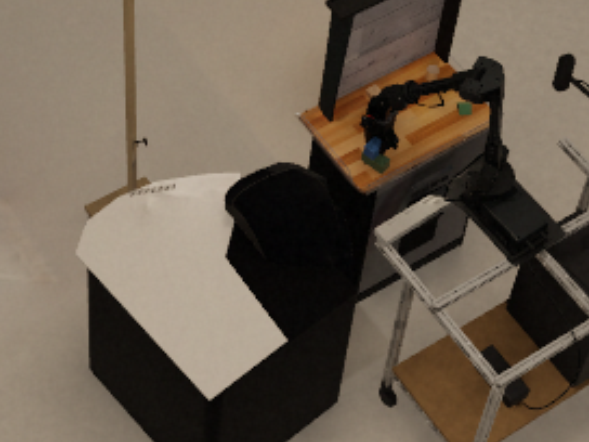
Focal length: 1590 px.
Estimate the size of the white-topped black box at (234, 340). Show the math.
Physical size ≈ 70.0 cm
Edges: (111, 201), (307, 424)
Apparent size = √((307 − 111)² + (424 − 201)²) = 297 px
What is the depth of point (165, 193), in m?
3.49
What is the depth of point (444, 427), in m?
3.54
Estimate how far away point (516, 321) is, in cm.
372.2
